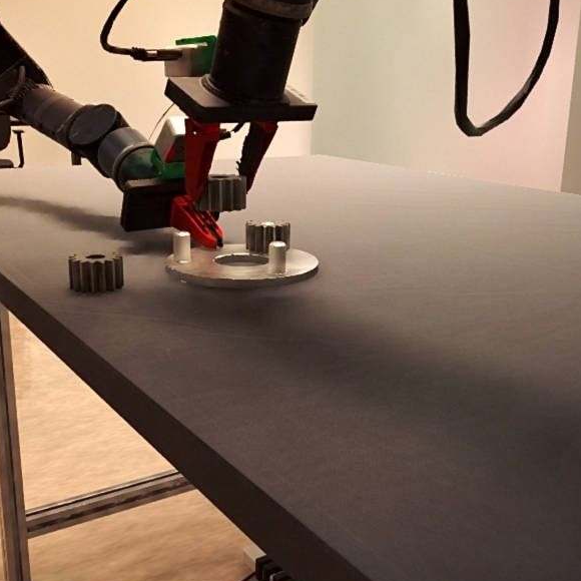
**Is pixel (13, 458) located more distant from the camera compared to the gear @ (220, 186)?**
Yes

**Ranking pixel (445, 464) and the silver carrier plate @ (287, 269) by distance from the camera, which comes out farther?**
The silver carrier plate @ (287, 269)

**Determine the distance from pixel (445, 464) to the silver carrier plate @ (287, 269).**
33.7 cm

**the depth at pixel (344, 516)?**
30.5 cm

